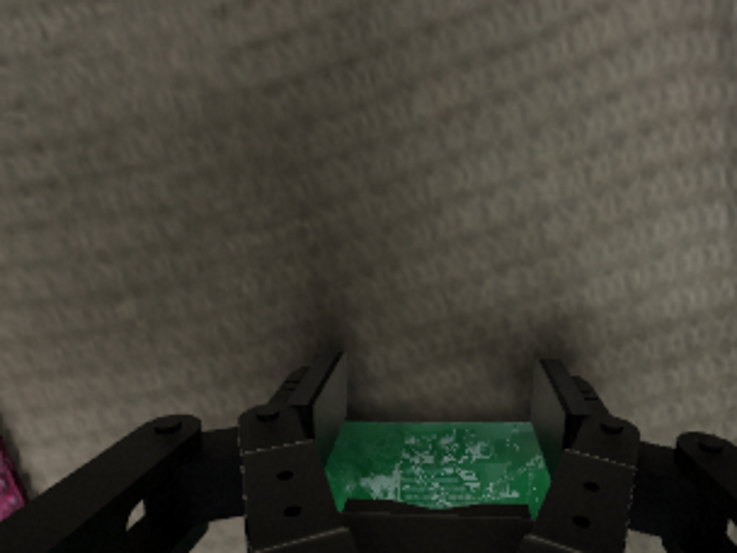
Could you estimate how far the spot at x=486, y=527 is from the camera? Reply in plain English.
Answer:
The camera is 77 mm from the spot at x=486, y=527.
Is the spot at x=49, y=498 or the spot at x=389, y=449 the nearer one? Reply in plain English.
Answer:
The nearer one is the spot at x=49, y=498.
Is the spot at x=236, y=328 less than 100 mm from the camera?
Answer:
No.
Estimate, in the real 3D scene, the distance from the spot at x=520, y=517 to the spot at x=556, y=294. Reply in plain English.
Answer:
Straight line: 77 mm.
